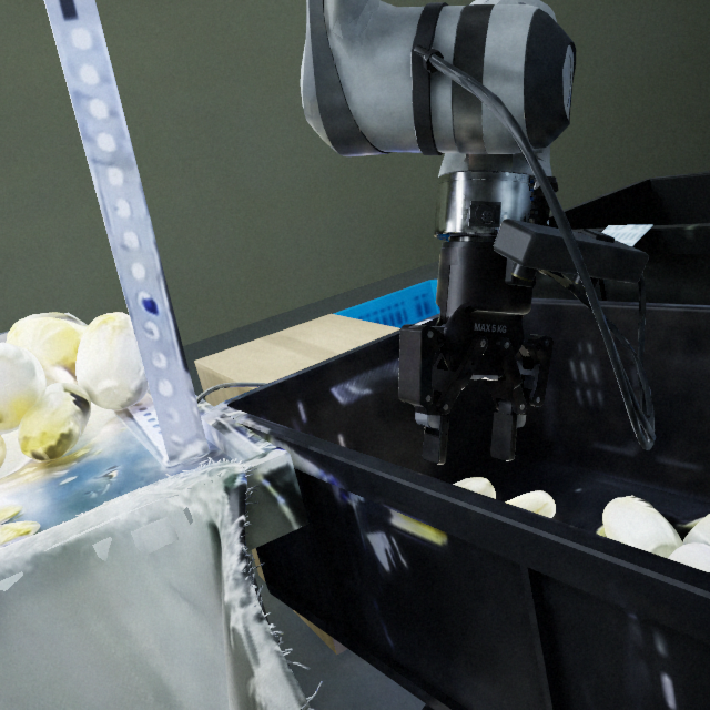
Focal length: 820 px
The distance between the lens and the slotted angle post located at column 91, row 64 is sixty-one centimetres.
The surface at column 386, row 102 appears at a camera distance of fifty-three centimetres.
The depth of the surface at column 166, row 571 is fifty-six centimetres.
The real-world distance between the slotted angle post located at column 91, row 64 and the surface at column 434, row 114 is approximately twenty-seven centimetres.
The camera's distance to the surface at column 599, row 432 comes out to ninety-two centimetres.
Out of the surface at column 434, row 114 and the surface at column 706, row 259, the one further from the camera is the surface at column 706, row 259.
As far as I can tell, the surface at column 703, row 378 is seventy-nine centimetres from the camera.
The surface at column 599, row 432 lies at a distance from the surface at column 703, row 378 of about sixteen centimetres.
